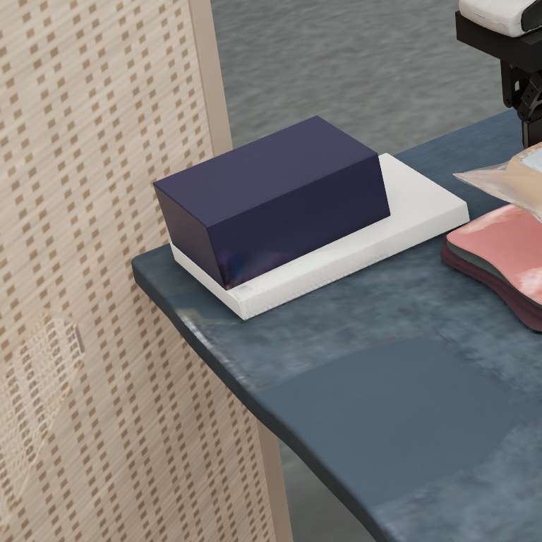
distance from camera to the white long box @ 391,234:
139 cm
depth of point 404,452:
116 cm
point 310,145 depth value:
139 cm
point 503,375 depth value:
123 cm
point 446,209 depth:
141 cm
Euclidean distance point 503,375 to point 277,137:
35 cm
